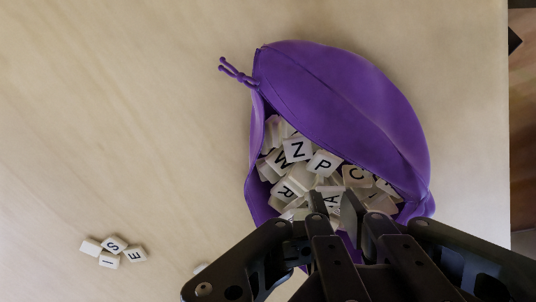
To face the tile at (301, 150) head-on, the hand should translate two centimetres to the left and three centimetres up.
The scene depth at the tile at (301, 150) is seventeen centimetres.
